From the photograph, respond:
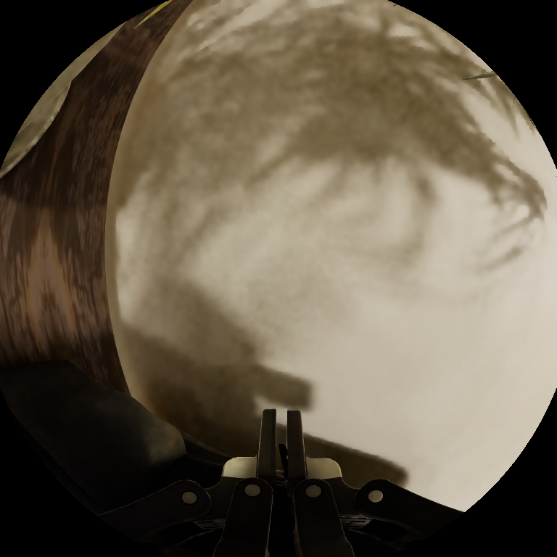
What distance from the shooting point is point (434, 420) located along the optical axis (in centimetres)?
8.7

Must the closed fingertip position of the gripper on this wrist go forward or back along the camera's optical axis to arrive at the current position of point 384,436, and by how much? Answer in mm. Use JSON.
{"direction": "forward", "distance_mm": 18}

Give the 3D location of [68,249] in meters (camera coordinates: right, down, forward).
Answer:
(-0.195, -0.027, 0.119)

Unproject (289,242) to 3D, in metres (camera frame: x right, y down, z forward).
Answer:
(0.006, -0.019, 0.110)

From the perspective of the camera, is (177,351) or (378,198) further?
(177,351)

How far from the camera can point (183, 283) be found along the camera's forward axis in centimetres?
14.5

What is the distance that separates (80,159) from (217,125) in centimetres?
14.5

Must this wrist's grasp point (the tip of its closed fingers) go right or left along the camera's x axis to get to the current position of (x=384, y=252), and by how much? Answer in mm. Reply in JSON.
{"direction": "right", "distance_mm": 52}

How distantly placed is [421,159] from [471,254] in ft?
0.184

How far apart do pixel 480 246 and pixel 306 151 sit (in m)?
0.109

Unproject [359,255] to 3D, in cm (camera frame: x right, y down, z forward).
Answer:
(4.1, -1.1, 9.7)

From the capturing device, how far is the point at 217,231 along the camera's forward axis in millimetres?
127

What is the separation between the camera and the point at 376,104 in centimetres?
7.9

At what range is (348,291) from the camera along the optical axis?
102 millimetres

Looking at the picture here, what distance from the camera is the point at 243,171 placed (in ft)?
0.377

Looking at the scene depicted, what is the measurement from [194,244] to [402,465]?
243 millimetres

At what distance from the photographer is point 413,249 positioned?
3.40 inches

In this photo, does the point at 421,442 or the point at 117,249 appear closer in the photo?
the point at 421,442

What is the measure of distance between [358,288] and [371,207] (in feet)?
0.137

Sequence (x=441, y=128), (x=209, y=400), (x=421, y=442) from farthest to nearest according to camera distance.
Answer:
(x=209, y=400), (x=421, y=442), (x=441, y=128)

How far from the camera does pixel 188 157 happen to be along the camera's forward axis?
0.428ft

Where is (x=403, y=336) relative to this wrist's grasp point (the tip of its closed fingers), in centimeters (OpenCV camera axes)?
(6.6, -3.9, 1.0)

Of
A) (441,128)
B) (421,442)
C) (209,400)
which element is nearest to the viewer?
(441,128)

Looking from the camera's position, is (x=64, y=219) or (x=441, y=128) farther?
(x=64, y=219)

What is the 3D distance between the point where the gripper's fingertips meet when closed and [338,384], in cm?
4.4

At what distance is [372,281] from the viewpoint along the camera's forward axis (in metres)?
0.096

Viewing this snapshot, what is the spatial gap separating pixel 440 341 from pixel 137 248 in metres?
0.249
